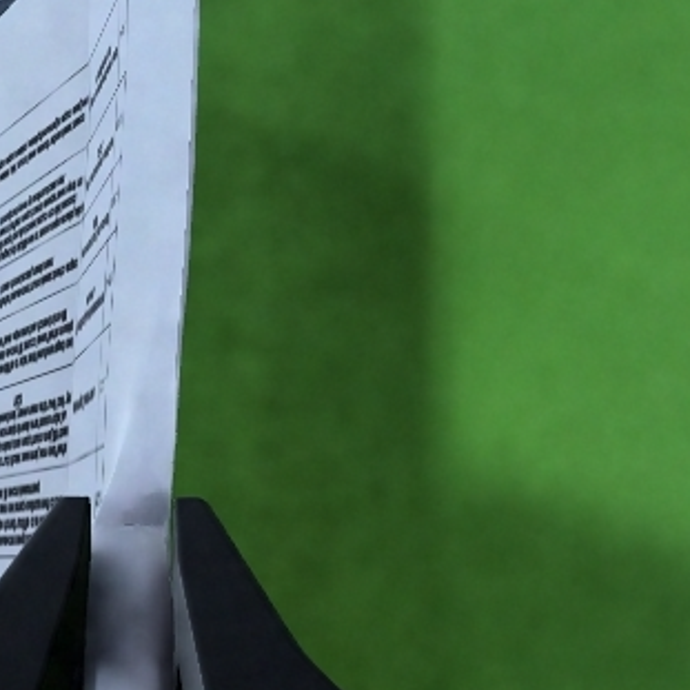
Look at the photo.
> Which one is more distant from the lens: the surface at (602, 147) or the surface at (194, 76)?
My answer is the surface at (602, 147).
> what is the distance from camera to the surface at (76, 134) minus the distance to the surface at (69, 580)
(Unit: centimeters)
Estimated 12.4 centimeters.
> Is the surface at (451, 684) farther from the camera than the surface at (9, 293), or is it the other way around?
I think the surface at (9, 293).
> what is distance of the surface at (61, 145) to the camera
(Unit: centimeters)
The depth is 22.0 centimeters.
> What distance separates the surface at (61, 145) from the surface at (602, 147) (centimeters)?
Around 10.6 centimeters, point to point.
